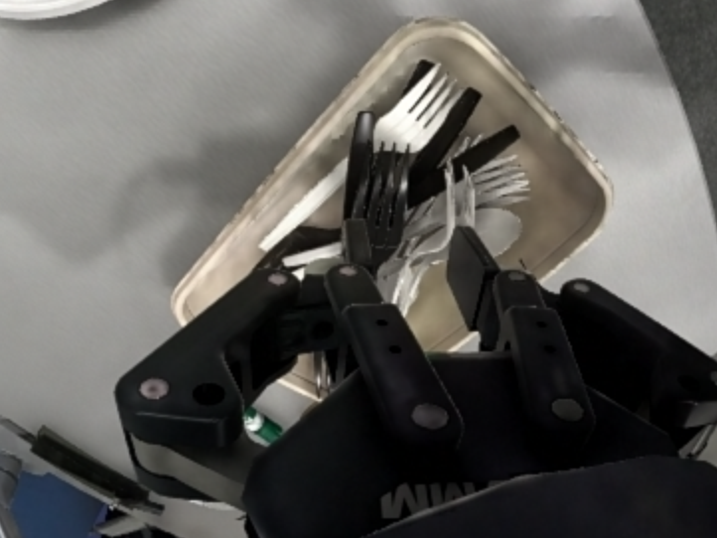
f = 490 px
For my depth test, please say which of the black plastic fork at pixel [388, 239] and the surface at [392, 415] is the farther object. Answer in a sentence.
Of the pair the black plastic fork at pixel [388, 239] and the surface at [392, 415], the one farther out is the black plastic fork at pixel [388, 239].
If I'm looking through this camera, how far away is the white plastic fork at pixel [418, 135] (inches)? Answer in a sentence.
From the lens, the white plastic fork at pixel [418, 135] is about 9.1 inches away.
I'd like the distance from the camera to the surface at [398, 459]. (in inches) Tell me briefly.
The scene depth at the surface at [398, 459] is 3.0 inches.
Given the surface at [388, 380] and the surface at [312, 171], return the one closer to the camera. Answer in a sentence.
Of the surface at [388, 380] and the surface at [312, 171], the one in front from the camera's view is the surface at [388, 380].
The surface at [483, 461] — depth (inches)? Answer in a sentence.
Seen from the camera, the surface at [483, 461] lies at a depth of 3.0 inches.
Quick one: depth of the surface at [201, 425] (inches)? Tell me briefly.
The scene depth at the surface at [201, 425] is 3.0 inches.
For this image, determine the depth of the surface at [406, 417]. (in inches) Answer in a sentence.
From where the picture was taken, the surface at [406, 417] is about 3.0 inches away.
